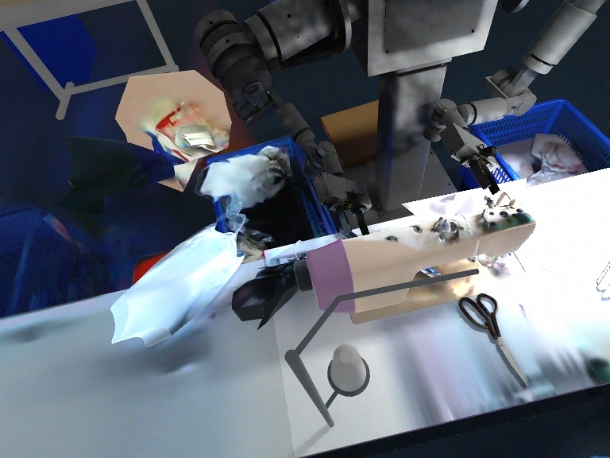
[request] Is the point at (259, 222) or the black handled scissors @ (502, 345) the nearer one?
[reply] The black handled scissors @ (502, 345).
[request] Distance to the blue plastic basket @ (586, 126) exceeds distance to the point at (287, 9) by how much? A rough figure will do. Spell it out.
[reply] Sixty-two centimetres.
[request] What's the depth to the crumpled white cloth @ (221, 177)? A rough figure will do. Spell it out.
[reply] One hundred forty-seven centimetres.
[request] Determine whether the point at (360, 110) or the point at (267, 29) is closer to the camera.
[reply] The point at (267, 29).
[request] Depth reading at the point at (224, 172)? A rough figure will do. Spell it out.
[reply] One hundred forty-eight centimetres.
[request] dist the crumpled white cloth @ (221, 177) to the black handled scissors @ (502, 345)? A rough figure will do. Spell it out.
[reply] One hundred thirteen centimetres.
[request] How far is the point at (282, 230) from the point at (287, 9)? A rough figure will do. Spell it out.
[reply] Eighty-two centimetres.
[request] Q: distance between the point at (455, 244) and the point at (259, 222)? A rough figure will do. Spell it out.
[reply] Eighty-six centimetres.
